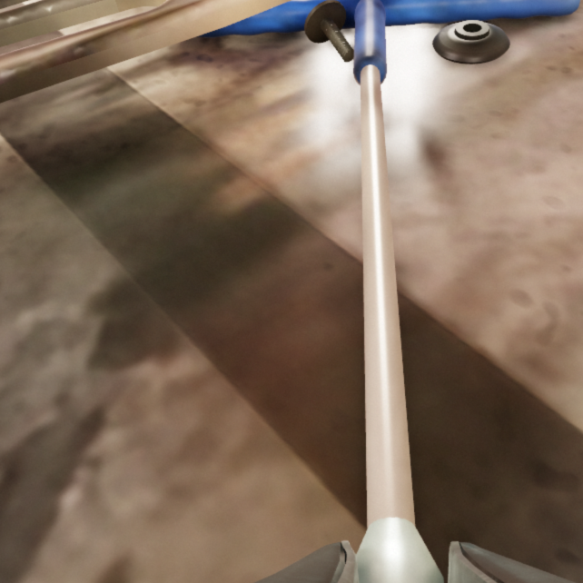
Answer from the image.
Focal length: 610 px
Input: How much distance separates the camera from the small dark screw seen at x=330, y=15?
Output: 268 mm
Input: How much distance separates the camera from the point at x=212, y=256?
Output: 195 mm
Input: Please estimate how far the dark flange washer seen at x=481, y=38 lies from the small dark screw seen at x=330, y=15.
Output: 64 mm
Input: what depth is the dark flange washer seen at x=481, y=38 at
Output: 254 mm
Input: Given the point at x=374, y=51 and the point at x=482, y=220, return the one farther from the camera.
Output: the point at x=374, y=51
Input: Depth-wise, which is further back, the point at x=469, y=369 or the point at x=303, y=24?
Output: the point at x=303, y=24
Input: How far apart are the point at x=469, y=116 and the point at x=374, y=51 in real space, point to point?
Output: 42 mm
